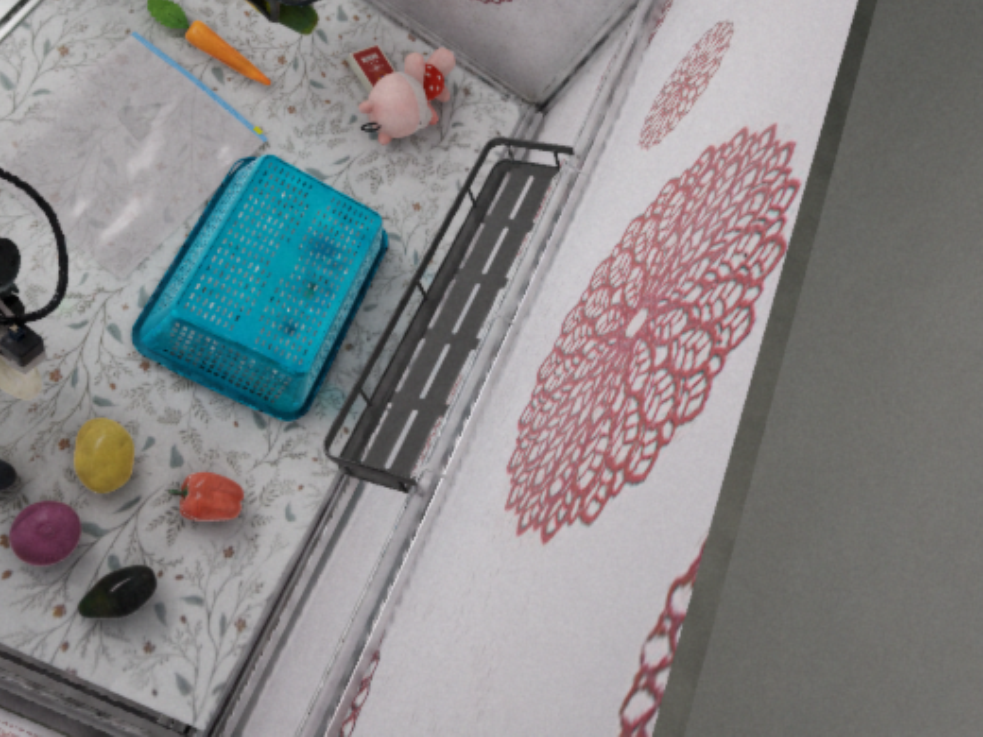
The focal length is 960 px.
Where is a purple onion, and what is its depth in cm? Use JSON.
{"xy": [55, 526], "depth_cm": 113.4}
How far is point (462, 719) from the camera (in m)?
0.654
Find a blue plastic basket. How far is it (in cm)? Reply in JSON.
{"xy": [299, 395], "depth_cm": 133.5}
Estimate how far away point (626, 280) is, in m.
0.867
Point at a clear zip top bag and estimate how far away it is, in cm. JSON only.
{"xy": [159, 159], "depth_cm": 140.3}
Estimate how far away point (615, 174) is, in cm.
111.7
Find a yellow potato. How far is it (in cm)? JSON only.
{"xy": [99, 463], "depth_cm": 118.4}
